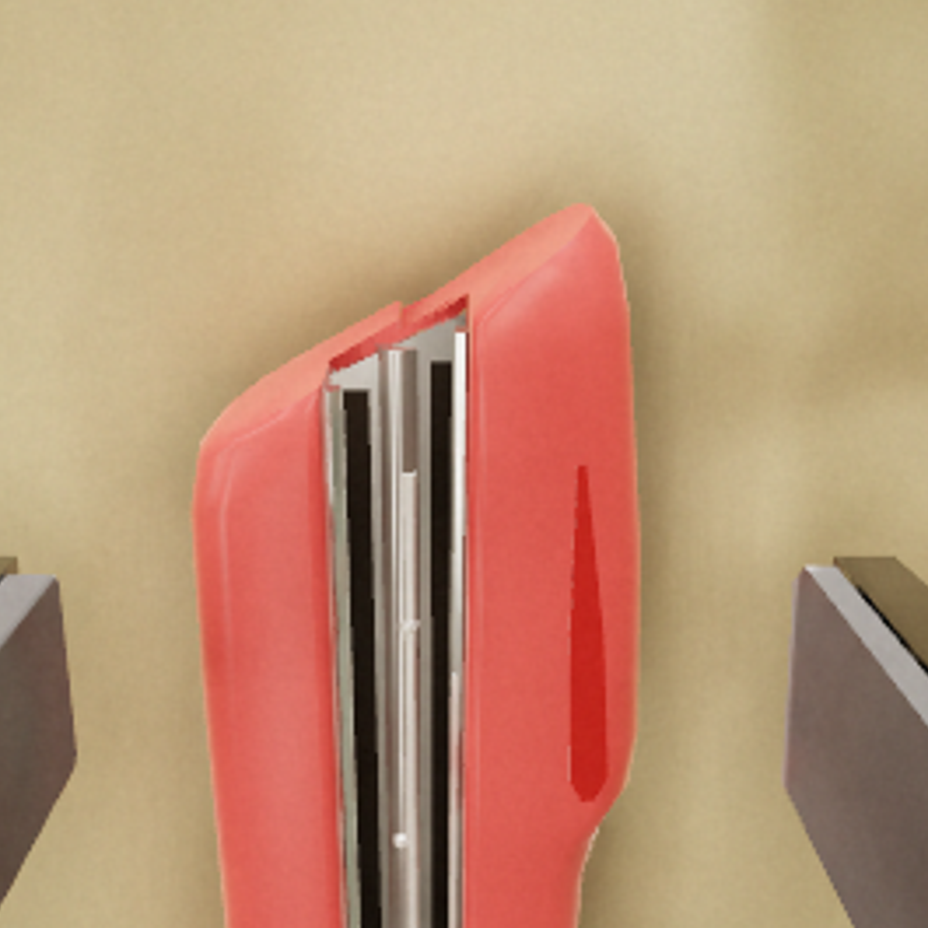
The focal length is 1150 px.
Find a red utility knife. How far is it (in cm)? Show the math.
Pixel: (488, 642)
Endpoints: (199, 660), (636, 639)
Apparent size = sqrt((636 - 199)**2 + (660 - 639)**2) = 438 px
Actual size ~ 3.1 cm
Depth = focal length * actual size / apparent size = 1150 * 3.1 / 438 = 8.1 cm
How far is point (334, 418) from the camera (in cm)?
7.6
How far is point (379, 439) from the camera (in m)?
0.08
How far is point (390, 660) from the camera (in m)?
0.09
